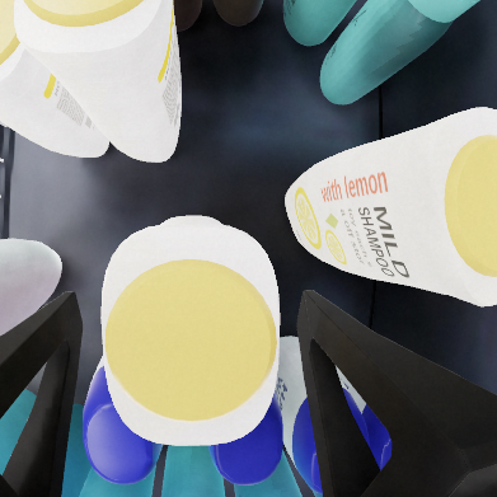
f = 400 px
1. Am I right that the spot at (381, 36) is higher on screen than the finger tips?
Yes.
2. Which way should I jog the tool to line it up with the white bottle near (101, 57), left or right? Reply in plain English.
That's left.
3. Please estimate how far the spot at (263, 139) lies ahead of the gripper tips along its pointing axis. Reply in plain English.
21.5 centimetres in the pointing direction.
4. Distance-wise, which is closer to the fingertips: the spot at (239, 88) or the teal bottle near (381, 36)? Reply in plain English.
The teal bottle near (381, 36) is the nearer one.
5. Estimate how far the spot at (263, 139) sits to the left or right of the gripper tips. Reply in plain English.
5.7 centimetres right.
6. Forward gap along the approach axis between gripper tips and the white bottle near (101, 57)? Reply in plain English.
1.9 centimetres more.
